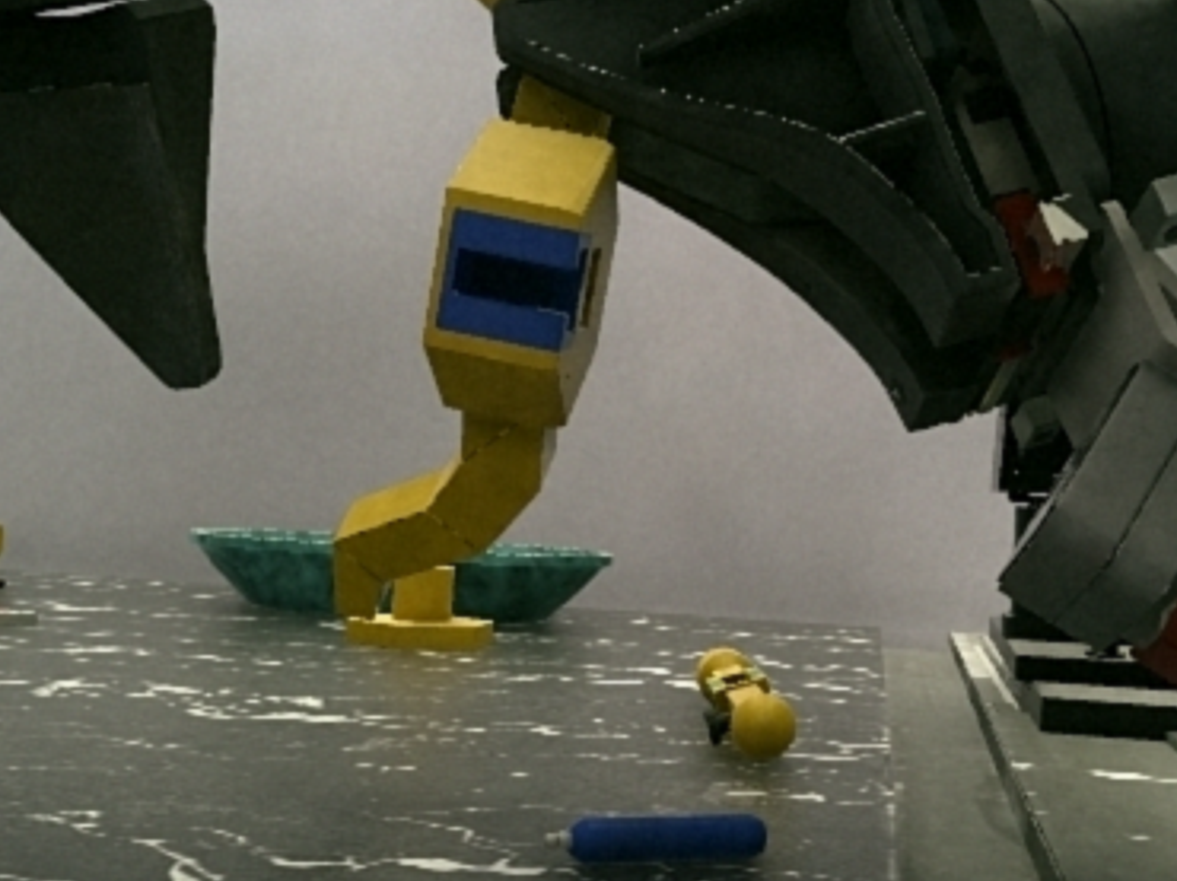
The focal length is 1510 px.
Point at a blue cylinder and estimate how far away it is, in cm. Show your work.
Location: (720, 828)
Edges: (544, 842), (766, 835)
Apparent size = √((766 − 544)² + (842 − 835)²) = 222 px
Actual size ≈ 4.5 cm
Depth = focal length × actual size ÷ apparent size = 1510 × 4.5 ÷ 222 = 30.6 cm
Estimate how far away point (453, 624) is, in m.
0.68
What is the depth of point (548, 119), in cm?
31.2
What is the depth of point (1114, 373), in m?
0.29
